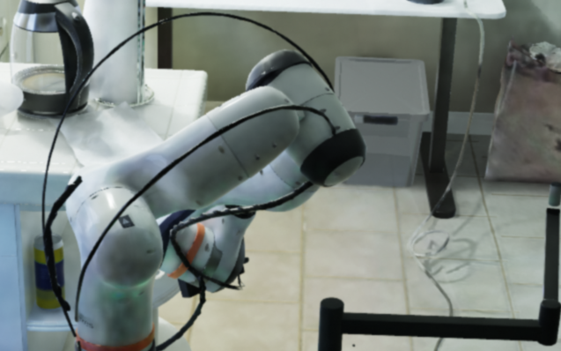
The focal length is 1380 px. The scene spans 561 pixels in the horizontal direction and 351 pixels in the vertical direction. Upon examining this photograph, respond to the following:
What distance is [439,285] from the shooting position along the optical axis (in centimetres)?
409.8

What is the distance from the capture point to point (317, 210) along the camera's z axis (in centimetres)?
452.4

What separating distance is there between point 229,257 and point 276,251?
1.975m

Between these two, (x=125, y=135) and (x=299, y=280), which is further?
(x=299, y=280)

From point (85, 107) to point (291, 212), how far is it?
177.9 centimetres

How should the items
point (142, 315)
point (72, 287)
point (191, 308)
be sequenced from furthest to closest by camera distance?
1. point (191, 308)
2. point (72, 287)
3. point (142, 315)

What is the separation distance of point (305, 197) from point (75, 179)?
1.234 feet

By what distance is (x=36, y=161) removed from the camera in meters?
2.577

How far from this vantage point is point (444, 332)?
182.4 cm

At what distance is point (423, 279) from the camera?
4129mm

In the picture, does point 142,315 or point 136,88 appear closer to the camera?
point 142,315

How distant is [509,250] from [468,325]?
2.539 meters

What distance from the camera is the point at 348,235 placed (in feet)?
14.326

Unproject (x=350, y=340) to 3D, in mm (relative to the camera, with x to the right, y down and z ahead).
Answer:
(194, 454, 3802)

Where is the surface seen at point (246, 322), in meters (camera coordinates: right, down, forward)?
(-0.096, 0.410, 3.873)

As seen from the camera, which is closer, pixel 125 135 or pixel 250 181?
pixel 250 181

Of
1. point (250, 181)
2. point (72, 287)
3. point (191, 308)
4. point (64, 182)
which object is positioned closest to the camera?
point (250, 181)

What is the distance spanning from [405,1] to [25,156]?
1.886m

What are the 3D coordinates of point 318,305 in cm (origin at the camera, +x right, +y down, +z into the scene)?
(10.9, 37.3, 396.9)

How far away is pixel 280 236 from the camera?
14.260 feet

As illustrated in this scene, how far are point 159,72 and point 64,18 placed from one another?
388 mm

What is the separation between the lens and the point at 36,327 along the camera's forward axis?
2.672 meters

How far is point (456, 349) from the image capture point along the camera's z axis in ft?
12.393
